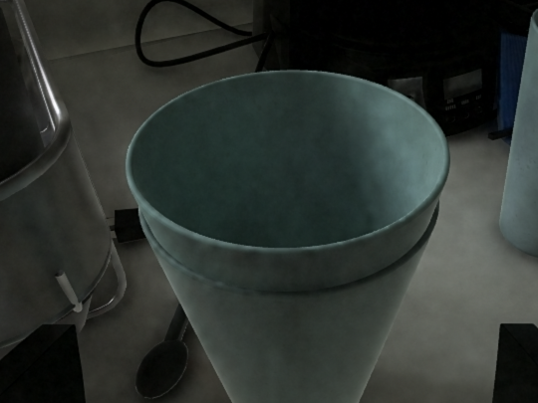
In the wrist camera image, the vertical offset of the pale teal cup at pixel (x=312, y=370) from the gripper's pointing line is 0.018 meters down.
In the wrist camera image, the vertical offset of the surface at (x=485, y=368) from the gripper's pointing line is 0.064 meters down.
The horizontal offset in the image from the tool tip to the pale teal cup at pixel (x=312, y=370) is 0.004 meters right.
